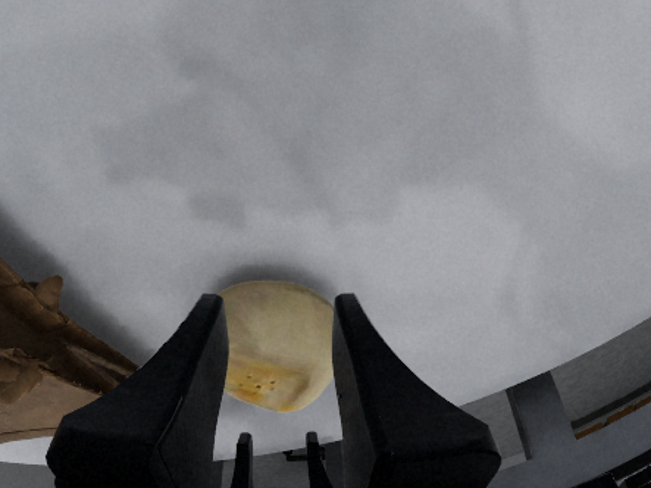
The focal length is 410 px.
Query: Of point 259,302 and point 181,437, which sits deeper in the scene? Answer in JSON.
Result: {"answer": "point 259,302"}
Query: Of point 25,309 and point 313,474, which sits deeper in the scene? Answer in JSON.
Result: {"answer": "point 313,474"}
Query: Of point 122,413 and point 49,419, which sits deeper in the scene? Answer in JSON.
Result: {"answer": "point 49,419"}
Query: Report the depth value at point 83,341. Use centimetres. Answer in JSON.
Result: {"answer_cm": 18.9}
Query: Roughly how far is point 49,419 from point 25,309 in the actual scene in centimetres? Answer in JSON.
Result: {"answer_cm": 10.7}
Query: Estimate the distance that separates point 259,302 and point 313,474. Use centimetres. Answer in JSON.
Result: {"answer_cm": 11.2}
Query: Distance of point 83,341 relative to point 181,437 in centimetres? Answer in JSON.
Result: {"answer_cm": 15.9}
